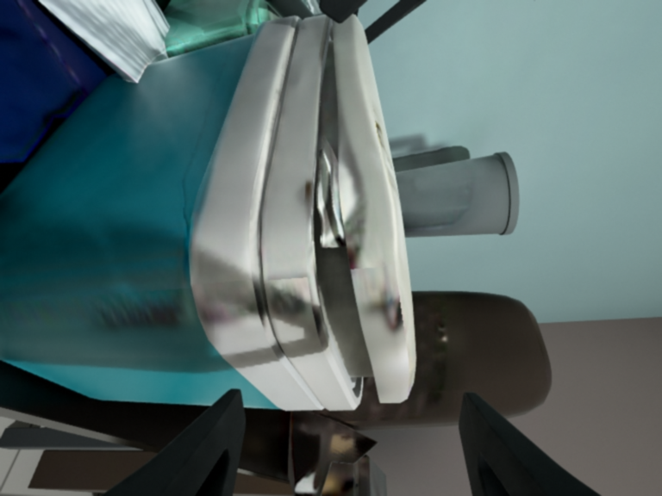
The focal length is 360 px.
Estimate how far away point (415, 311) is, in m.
0.69
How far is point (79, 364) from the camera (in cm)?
17.6
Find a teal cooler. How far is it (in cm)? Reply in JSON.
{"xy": [193, 297], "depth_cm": 13.6}
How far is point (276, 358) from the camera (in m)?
0.15
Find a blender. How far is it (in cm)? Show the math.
Position in the image: (440, 203)
Endpoints: (454, 162), (465, 235)
Size in the image = √((465 - 454)² + (235 - 162)²) = 74 px
Physical size ≈ 13.1 cm
Depth = focal length × physical size / size in the image = 360 × 13.1 / 74 = 63.7 cm
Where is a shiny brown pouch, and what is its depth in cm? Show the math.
Position in the image: (347, 445)
Endpoints: (288, 452), (363, 455)
Size in the image = √((363 - 288)² + (455 - 452)²) = 75 px
Physical size ≈ 13.0 cm
Depth = focal length × physical size / size in the image = 360 × 13.0 / 75 = 62.4 cm
